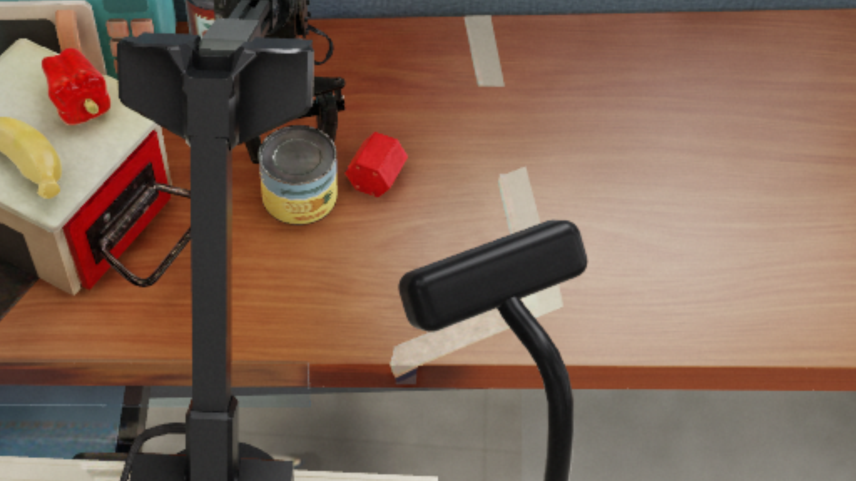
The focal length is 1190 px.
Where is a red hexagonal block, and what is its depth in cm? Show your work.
Position in the image: (388, 154)
Edges: (360, 191), (392, 137)
Size in pixels = √((392 − 360)² + (191 − 137)²) = 63 px
Actual size ≈ 5.5 cm
Depth = focal length × actual size ÷ size in pixels = 1190 × 5.5 ÷ 63 = 103.9 cm
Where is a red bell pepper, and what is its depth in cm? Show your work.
Position in the image: (76, 74)
Edges: (48, 96), (102, 75)
Size in pixels = √((102 − 48)² + (96 − 75)²) = 58 px
Actual size ≈ 4.5 cm
Depth = focal length × actual size ÷ size in pixels = 1190 × 4.5 ÷ 58 = 92.3 cm
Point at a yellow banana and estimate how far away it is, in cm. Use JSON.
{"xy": [47, 164], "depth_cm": 89.0}
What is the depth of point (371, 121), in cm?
110.0
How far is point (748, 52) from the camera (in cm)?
116.1
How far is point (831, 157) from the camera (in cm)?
107.6
